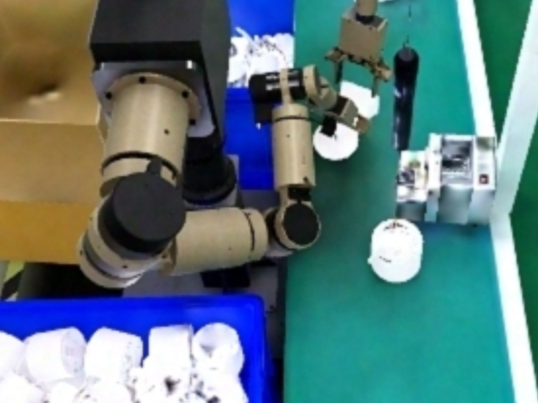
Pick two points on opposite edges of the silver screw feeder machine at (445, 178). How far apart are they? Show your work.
True size ≈ 17.7 cm
Edge pixels: (442, 222), (449, 134)
Size in the image = √((449 - 442)² + (222 - 134)²) = 88 px
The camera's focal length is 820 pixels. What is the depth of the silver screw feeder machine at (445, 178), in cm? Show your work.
Depth = focal length · true size / size in the image = 820 · 17.7 / 88 = 164.9 cm
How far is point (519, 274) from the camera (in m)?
1.612
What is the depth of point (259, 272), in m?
2.112
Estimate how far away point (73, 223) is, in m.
2.311
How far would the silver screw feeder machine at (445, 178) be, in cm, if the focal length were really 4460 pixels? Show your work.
Depth = focal length · true size / size in the image = 4460 · 17.7 / 88 = 897.1 cm
